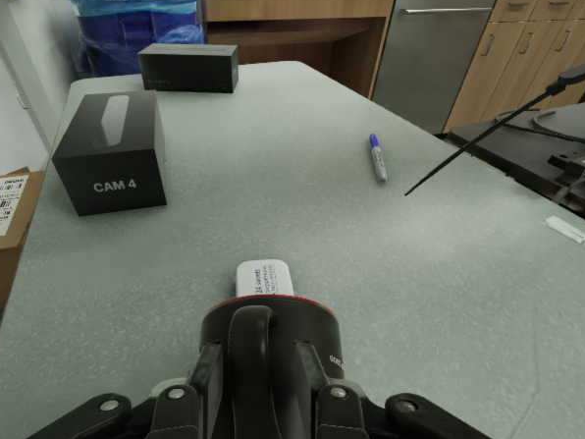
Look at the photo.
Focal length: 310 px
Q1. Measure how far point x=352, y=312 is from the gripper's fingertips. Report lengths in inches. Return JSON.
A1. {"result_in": 6}

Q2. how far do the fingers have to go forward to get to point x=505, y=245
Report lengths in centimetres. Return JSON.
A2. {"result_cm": 19}

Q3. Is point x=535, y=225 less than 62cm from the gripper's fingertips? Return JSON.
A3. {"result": true}

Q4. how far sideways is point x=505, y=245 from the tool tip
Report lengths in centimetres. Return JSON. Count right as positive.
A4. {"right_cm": 26}

